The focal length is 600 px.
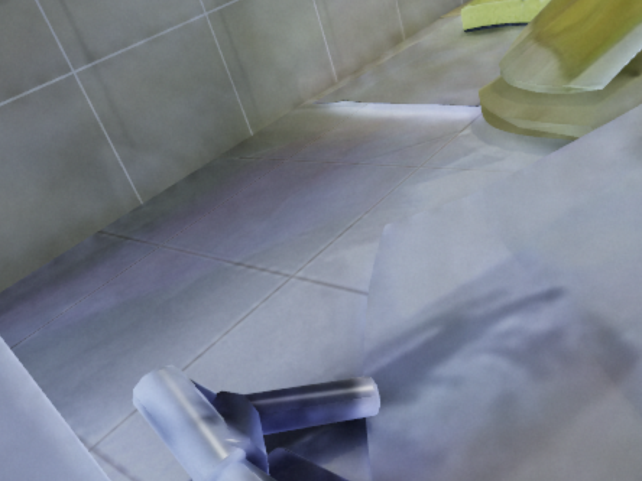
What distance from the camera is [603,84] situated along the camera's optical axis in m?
0.290

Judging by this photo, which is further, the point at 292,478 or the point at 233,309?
the point at 233,309

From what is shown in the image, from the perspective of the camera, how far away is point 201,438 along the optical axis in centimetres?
13.5

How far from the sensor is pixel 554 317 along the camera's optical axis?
0.192m

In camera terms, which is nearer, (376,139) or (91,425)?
(91,425)

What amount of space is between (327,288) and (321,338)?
3.4cm

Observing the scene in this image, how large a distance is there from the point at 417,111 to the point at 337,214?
0.138 meters

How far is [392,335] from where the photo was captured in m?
0.212

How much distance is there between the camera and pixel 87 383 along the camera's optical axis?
0.247 m

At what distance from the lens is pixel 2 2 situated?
1.134 ft

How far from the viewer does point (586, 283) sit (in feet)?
0.648

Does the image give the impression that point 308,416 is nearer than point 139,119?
Yes

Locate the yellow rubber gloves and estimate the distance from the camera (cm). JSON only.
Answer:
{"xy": [589, 39], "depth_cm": 31.4}

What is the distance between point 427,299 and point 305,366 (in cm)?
5.2

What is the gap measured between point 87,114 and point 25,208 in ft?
0.230

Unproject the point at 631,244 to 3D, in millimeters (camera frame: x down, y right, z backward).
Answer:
(1, 107, -202)

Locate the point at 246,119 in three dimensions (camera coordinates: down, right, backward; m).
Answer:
(-0.094, -0.058, -0.477)

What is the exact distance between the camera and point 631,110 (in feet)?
0.912
